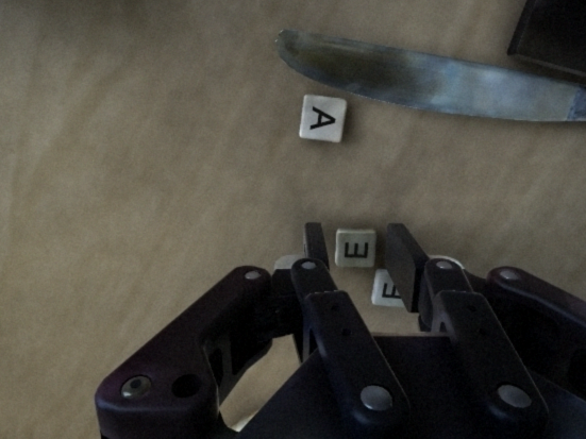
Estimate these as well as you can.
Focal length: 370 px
### the single letter tile seen at column 328, row 111, width
19 mm

### Compute the norm of the vector from the single letter tile seen at column 328, row 111 to the table knife seen at column 436, row 87.
47 mm

